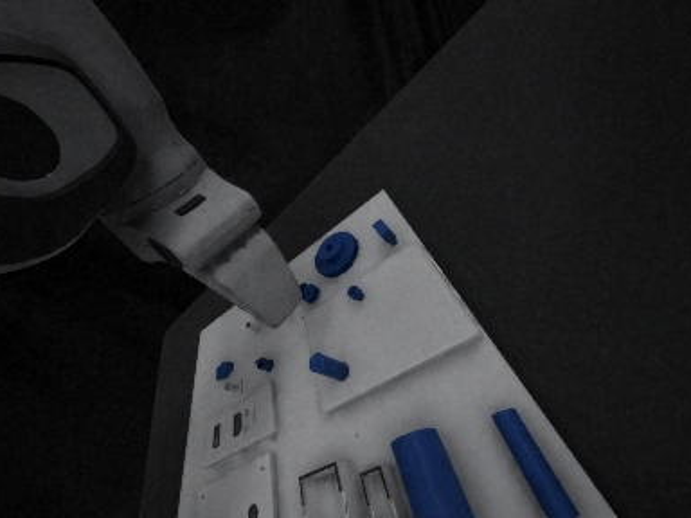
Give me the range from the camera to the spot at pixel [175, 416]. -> approximately 40 centimetres
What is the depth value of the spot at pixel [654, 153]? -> approximately 22 centimetres
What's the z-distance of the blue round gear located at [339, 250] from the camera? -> approximately 33 centimetres
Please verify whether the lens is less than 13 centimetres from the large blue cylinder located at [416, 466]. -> no
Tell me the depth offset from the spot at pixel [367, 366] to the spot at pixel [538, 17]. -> approximately 12 centimetres
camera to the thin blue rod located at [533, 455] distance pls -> approximately 16 centimetres
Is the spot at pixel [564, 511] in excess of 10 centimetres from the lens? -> yes
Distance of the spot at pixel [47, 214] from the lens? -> approximately 10 centimetres
